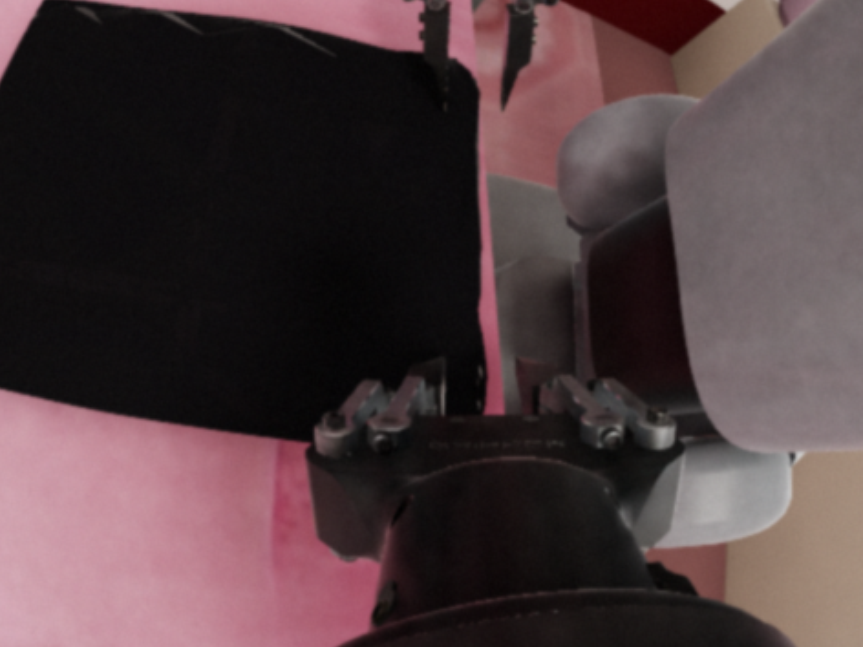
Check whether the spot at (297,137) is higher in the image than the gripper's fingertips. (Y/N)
Y.
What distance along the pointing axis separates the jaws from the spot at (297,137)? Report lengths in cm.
Something like 2.2 cm.
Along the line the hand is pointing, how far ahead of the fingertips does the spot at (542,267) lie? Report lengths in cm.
30.8 cm more.
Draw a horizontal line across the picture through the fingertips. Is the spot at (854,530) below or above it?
The spot at (854,530) appears below the fingertips in the picture.
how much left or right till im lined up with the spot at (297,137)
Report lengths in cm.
Roughly 8.9 cm to the left.
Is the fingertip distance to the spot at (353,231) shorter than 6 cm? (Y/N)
N
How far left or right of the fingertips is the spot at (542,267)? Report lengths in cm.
7.7 cm to the right, approximately.
